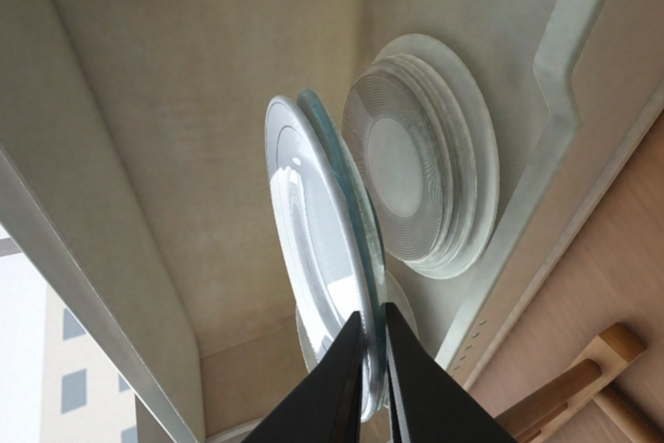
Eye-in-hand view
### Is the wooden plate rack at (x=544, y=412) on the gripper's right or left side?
The side of the gripper that the wooden plate rack at (x=544, y=412) is on is the right.

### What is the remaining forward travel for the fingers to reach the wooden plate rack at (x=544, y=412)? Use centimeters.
Only counting the approach direction, the wooden plate rack at (x=544, y=412) is forward of the fingertip plane by 1.2 cm.

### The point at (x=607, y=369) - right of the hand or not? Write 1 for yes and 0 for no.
1

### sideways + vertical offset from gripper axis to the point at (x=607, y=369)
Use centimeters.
In the end effector's frame, pointing the fingers straight at the point at (x=607, y=369) calls for a shift of 11.6 cm right and 6.0 cm down.

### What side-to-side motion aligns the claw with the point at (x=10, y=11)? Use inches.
To line the gripper up with the point at (x=10, y=11), it needs to move 7.1 in left.

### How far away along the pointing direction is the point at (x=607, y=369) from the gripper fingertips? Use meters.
The remaining forward travel before the fingers are even with the point at (x=607, y=369) is 0.030 m.

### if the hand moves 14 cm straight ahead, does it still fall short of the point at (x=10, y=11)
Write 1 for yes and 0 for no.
0

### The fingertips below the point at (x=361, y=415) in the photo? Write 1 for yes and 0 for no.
0.

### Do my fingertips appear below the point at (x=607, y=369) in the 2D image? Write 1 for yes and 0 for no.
0.

